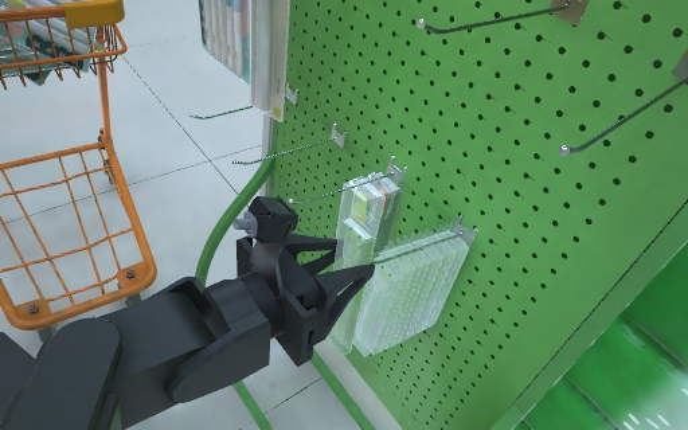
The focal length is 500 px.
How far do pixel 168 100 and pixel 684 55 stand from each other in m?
1.717

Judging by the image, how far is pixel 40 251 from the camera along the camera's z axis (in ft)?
4.090

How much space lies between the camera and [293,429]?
103.0 cm

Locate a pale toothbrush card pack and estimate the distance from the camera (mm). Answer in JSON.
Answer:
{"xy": [270, 24], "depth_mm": 541}

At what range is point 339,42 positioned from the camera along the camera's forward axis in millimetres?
675

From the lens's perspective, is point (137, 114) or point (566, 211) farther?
point (137, 114)

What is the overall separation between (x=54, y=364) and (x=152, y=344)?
0.058m

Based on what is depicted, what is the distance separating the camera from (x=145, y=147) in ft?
5.240

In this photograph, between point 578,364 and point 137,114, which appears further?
point 137,114

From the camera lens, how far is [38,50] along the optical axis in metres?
0.667

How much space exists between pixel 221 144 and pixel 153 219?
39.7 cm

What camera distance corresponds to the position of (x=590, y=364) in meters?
0.589

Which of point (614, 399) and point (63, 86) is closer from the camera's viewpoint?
point (614, 399)

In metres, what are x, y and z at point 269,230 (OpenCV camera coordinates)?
(-0.051, 0.011, 0.340)

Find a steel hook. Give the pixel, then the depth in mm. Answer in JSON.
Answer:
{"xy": [337, 136], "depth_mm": 748}

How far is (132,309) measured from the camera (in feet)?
1.158

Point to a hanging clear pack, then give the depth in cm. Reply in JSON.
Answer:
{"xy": [410, 307], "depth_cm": 60.0}

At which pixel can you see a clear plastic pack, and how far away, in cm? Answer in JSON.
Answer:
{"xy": [355, 231], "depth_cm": 43.0}

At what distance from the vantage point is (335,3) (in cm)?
65.4

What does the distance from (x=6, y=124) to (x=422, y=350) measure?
4.983ft

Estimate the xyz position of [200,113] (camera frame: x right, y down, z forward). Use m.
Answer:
(-0.511, -0.362, 1.775)
